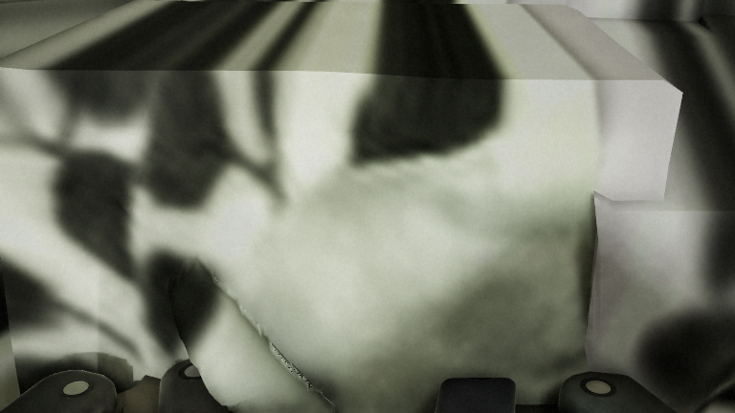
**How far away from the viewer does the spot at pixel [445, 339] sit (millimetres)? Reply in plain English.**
Along the camera's viewing axis, the spot at pixel [445, 339] is 140 mm out.

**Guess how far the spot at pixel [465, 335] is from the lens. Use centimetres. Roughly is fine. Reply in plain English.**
The spot at pixel [465, 335] appears at a camera distance of 14 cm.

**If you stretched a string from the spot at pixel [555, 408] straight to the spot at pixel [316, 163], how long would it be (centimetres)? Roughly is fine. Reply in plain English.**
Straight-line distance, the spot at pixel [555, 408] to the spot at pixel [316, 163]: 6 cm.

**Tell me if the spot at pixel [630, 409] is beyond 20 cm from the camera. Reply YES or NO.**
NO

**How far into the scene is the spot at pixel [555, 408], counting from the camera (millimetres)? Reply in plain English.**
Measured from the camera, the spot at pixel [555, 408] is 142 mm away.

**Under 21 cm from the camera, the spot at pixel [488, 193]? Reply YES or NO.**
YES

